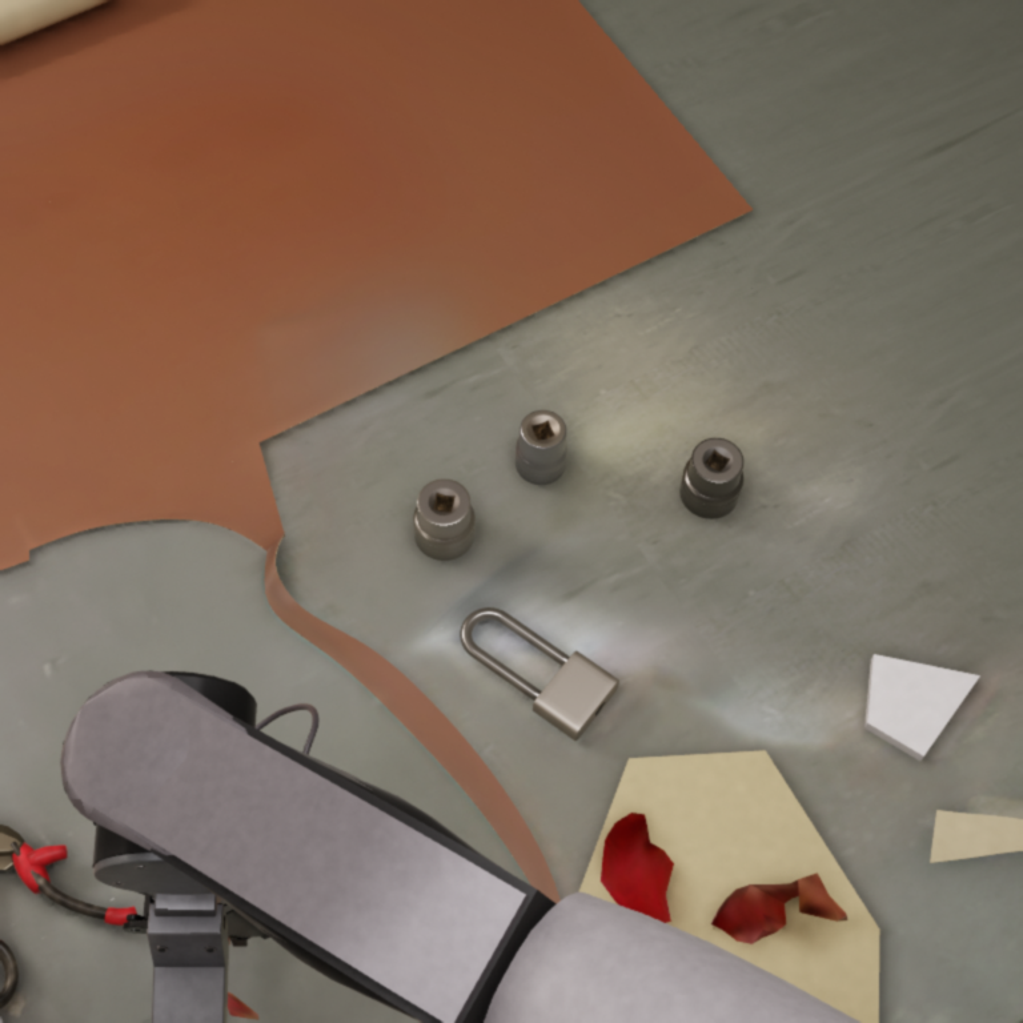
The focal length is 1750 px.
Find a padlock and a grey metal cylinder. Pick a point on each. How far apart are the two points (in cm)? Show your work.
Padlock: pixel (573, 709), depth ≈ 109.1 cm
Grey metal cylinder: pixel (434, 506), depth ≈ 113.5 cm
Difference in the image plane ≈ 15.4 cm
Depth difference = 113.5 - 109.1 = 4.4 cm
Total distance = sqrt(difference in the image plane^2 + depth difference^2) = sqrt(15.4^2 + 4.4^2) = 16.0 cm
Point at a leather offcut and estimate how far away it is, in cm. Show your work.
Location: (648, 870)
Edge pixels: (602, 865), (672, 868)
Span in the image = sqrt((672 - 602)^2 + (868 - 865)^2) = 70 px
Actual span ≈ 4.2 cm
Depth = focal length * actual span / span in the image = 1750 * 4.2 / 70 = 105.0 cm
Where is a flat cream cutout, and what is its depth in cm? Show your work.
Location: (950, 846)
Edge pixels: (976, 814), (976, 857)
Span in the image = 857 - 814 = 43 px
Actual span ≈ 2.7 cm
Depth = focal length * actual span / span in the image = 1750 * 2.7 / 43 = 109.9 cm
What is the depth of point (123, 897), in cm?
104.3
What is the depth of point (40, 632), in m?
1.126
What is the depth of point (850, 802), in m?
1.084
